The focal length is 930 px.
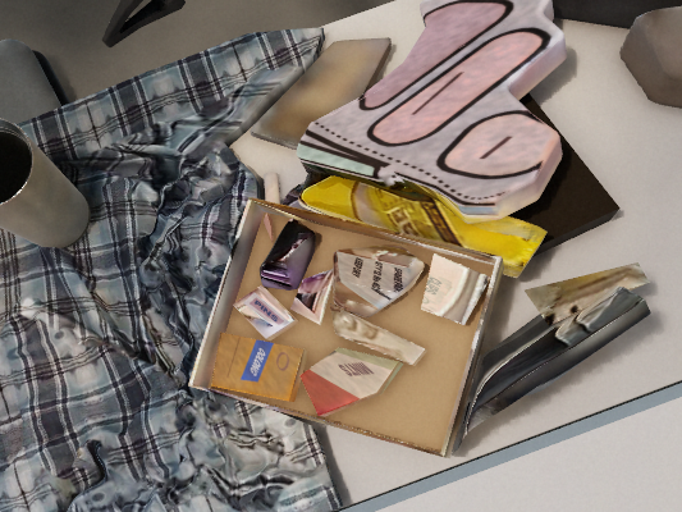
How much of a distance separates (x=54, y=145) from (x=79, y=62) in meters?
0.915

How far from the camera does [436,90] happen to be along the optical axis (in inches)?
34.85

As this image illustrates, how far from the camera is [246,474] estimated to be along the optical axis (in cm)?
85.7

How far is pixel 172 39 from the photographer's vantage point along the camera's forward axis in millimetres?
1840

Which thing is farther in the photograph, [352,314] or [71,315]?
[71,315]

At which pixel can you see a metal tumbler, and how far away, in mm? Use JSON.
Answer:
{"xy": [21, 191], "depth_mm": 801}

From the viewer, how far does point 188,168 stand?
0.960 metres

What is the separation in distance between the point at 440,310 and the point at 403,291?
0.040 m

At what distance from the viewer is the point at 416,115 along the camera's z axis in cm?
87.7

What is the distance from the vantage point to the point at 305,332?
2.884 feet

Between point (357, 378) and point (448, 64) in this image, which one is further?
point (448, 64)

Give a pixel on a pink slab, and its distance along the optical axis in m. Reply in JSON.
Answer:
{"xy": [483, 135], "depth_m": 0.848}

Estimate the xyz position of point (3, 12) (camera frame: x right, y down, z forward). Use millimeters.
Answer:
(-677, -489, 1878)

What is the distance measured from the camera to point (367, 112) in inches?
35.26

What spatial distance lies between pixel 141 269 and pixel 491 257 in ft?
1.140

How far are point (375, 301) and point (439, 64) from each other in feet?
0.791

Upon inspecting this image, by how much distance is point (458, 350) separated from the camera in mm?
846

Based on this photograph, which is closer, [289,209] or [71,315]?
[289,209]

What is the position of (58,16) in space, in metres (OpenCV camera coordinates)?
(-0.565, -0.479, 1.868)
